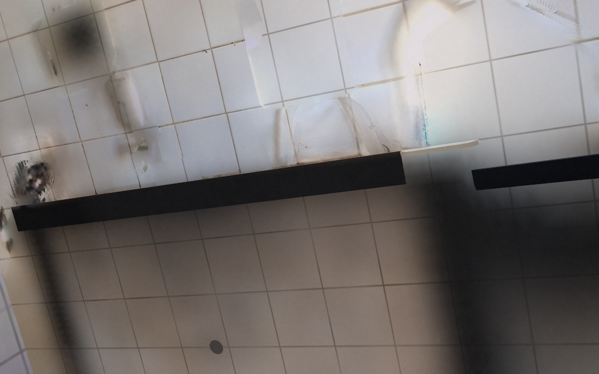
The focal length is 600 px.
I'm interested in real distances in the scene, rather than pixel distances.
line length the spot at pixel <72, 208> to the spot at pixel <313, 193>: 0.72 m
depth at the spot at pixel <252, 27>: 1.34 m
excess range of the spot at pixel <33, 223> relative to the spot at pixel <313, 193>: 0.36 m
